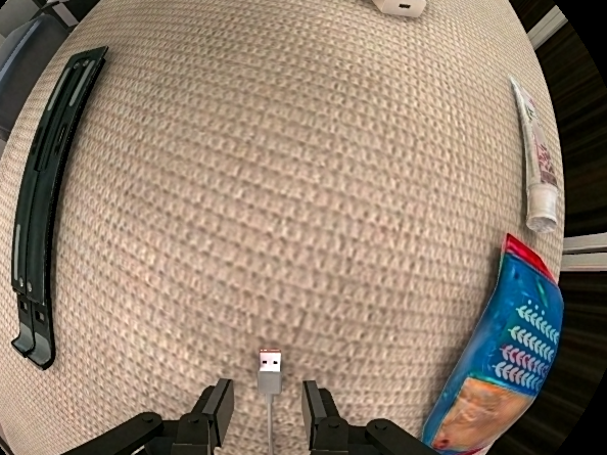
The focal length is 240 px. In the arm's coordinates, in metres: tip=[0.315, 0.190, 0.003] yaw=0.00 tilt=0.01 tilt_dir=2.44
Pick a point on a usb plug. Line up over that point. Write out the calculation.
Usb plug: pixel (271, 360)
Spot straight below the gripper: (268, 391)
Offset right in the picture ≈ 0.003 m
Offset up in the picture ≈ 0.022 m
Picture right, in the arm's axes = (cos(yaw), sin(yaw)) = (cos(0.00), sin(0.00)) = (1.000, 0.000)
Picture up, in the arm's axes = (-sin(yaw), cos(yaw)) = (0.000, 1.000)
Move = offset right × picture right + offset up × picture up = 0.003 × (1.000, 0.000) + 0.022 × (0.000, 1.000) = (0.003, 0.022) m
Target = tip + move = (0.315, 0.190) + (0.003, 0.022) = (0.318, 0.212) m
Length of the move = √(0.003² + 0.022²) = 0.022 m
Lined up before the move (within 0.02 m)? 0.022 ≥ 0.02, so no
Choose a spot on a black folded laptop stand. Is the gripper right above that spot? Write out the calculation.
Black folded laptop stand: pixel (49, 148)
Spot straight below the gripper: (268, 391)
Offset right in the picture ≈ -0.184 m
Offset up in the picture ≈ 0.160 m
Picture right, in the arm's axes = (cos(yaw), sin(yaw)) = (cos(0.00), sin(0.00)) = (1.000, 0.000)
Picture up, in the arm's axes = (-sin(yaw), cos(yaw)) = (0.000, 1.000)
Move = offset right × picture right + offset up × picture up = -0.184 × (1.000, 0.000) + 0.160 × (0.000, 1.000) = (-0.184, 0.160) m
Target = tip + move = (0.315, 0.190) + (-0.184, 0.160) = (0.131, 0.350) m
Length of the move = √((-0.184)² + 0.160²) = 0.244 m
Lined up (within 0.02 m)? 0.244 ≥ 0.02, so no
